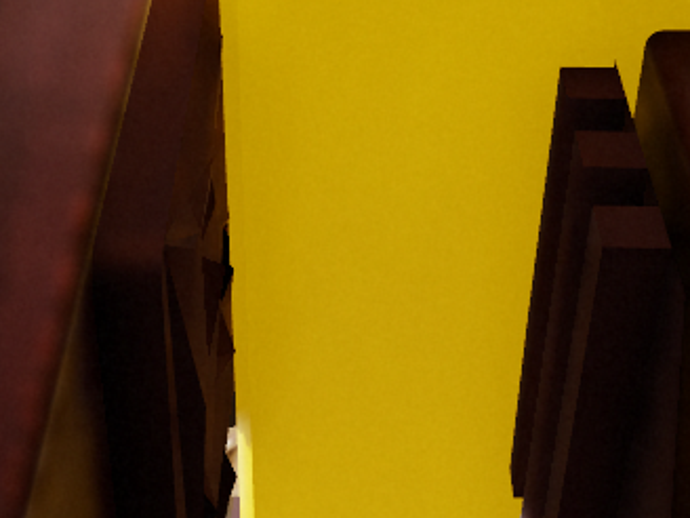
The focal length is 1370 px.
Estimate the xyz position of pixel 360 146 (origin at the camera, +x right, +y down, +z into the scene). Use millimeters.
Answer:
(1, -4, 50)

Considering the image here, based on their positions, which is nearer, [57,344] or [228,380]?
[57,344]

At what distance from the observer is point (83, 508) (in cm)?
3.8

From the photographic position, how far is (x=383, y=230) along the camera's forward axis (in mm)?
52

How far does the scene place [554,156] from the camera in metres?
0.05

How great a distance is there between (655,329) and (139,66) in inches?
0.74

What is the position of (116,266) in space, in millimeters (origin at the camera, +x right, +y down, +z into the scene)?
(-6, 0, 38)

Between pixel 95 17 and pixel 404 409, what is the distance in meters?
0.02

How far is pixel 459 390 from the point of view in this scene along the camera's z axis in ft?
0.19

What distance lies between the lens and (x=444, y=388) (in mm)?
57

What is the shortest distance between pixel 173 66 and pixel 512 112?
0.040 feet

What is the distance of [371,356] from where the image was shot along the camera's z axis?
5.6cm

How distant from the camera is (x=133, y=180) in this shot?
41 mm

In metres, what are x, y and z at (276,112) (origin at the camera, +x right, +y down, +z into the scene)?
(-0.002, -0.005, 0.049)

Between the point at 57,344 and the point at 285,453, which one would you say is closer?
the point at 57,344

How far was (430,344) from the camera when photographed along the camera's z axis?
55 millimetres

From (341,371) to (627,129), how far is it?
0.67 inches

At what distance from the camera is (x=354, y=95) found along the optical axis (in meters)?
0.05

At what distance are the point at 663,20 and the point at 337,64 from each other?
11 mm
